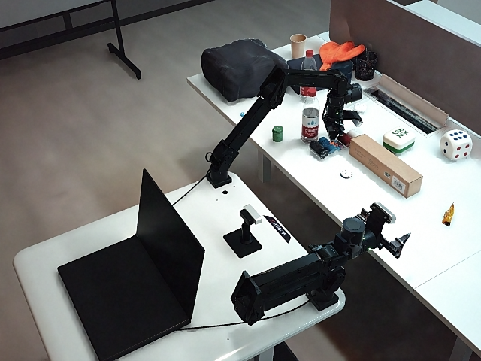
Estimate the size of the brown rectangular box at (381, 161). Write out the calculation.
True size ≈ 30.8 cm
Edges: (351, 138), (420, 191)
Apparent size = √((420 − 351)² + (191 − 138)²) = 87 px
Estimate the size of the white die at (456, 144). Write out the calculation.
True size ≈ 11.1 cm
Edges: (439, 144), (472, 144)
Apparent size = 472 − 439 = 33 px
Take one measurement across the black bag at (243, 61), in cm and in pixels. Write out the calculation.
True size ≈ 29.8 cm
Edges: (213, 87), (265, 43)
Apparent size = √((265 − 213)² + (87 − 43)²) = 68 px
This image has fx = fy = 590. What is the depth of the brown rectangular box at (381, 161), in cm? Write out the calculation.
Depth = focal length × true size ÷ apparent size = 590 × 30.8 ÷ 87 = 208.9 cm
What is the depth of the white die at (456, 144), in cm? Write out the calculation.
Depth = focal length × true size ÷ apparent size = 590 × 11.1 ÷ 33 = 198.5 cm
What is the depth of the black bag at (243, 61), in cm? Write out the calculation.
Depth = focal length × true size ÷ apparent size = 590 × 29.8 ÷ 68 = 258.6 cm
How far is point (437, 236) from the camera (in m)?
1.852
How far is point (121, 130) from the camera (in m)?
3.616
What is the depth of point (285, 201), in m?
3.093
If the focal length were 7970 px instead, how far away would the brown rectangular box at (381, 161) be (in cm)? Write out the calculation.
Depth = focal length × true size ÷ apparent size = 7970 × 30.8 ÷ 87 = 2821.6 cm
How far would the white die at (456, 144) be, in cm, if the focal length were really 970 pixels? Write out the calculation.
Depth = focal length × true size ÷ apparent size = 970 × 11.1 ÷ 33 = 326.3 cm
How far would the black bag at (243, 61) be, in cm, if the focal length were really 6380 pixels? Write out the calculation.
Depth = focal length × true size ÷ apparent size = 6380 × 29.8 ÷ 68 = 2795.9 cm
